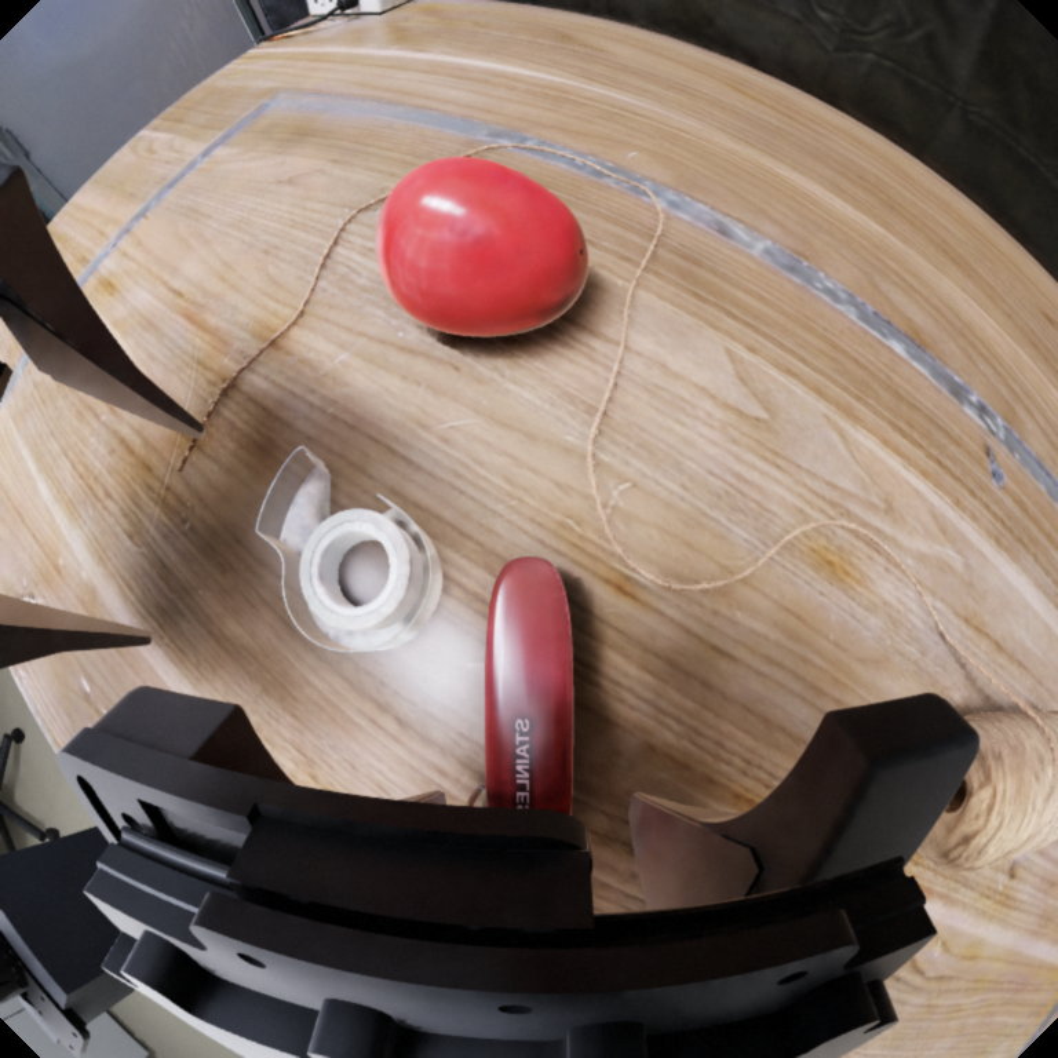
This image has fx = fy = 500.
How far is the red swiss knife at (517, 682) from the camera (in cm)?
15.9
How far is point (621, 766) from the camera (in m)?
0.171
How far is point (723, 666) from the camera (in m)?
0.177
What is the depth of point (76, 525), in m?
0.201
